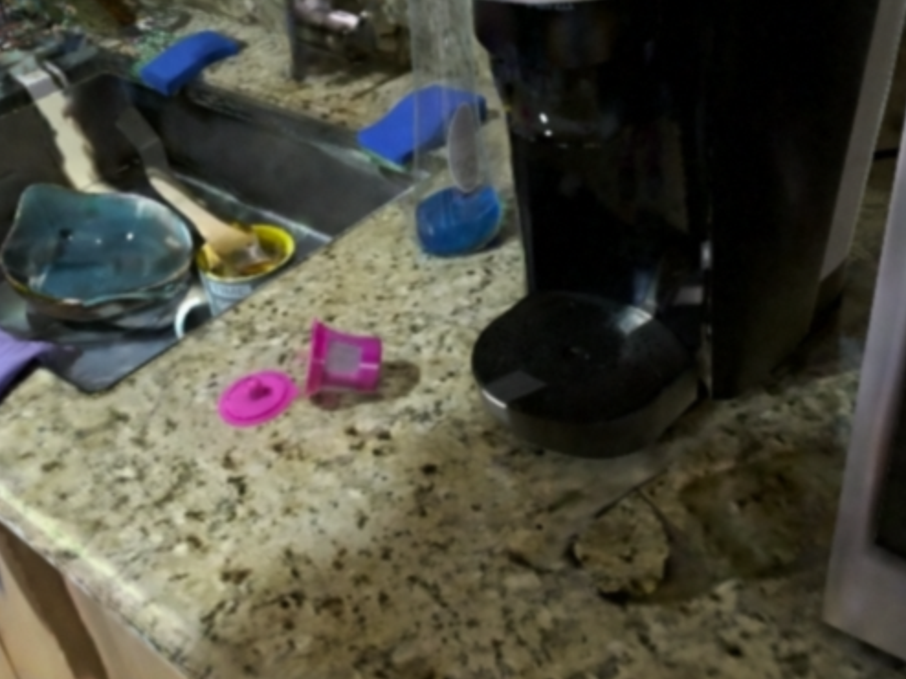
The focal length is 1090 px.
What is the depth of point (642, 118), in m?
0.543
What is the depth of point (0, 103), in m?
1.161
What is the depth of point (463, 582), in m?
0.560
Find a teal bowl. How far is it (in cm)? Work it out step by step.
Position in the image: (72, 250)
Endpoints: (2, 244), (188, 268)
Apparent size = sqrt((188 - 2)**2 + (268 - 244)**2) = 188 px
Actual size ~ 18.6 cm
Distance = focal length * actual size / apparent size = 1090 * 18.6 / 188 = 107.8 cm
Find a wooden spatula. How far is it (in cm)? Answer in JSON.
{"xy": [226, 232], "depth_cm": 97.4}
